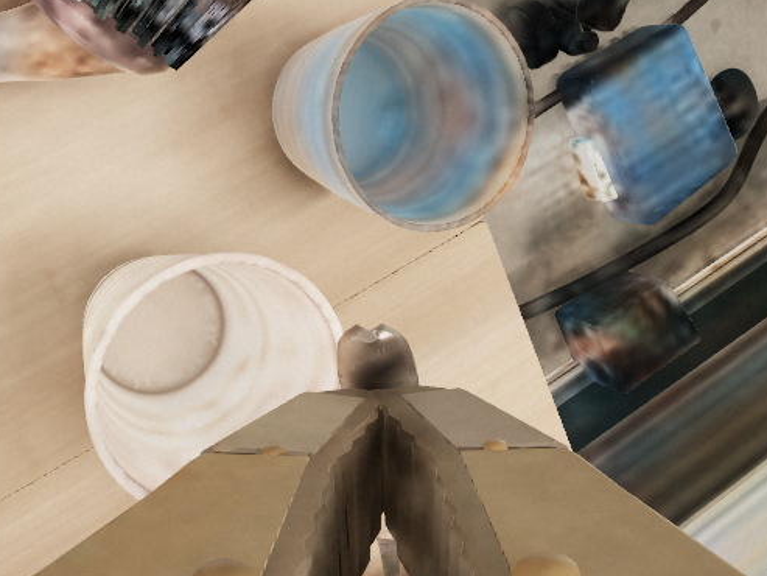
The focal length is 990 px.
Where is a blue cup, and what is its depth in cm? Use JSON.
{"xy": [389, 131], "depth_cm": 43.7}
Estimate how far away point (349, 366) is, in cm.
15.3
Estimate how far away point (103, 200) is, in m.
0.394
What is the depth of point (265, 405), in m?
0.375
